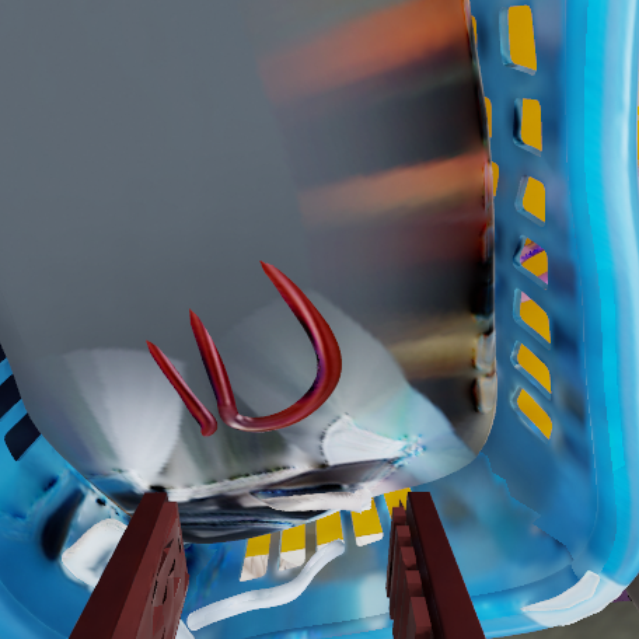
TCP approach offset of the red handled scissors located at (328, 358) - 0.069 m
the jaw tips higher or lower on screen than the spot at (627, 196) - Lower
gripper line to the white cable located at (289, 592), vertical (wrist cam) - Down by 0.070 m
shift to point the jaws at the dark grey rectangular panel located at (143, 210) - Left by 0.042 m and up by 0.047 m
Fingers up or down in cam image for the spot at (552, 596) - Down
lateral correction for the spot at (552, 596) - Right
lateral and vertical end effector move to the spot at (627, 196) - Right by 0.069 m and up by 0.056 m
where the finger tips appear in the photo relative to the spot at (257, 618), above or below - Above
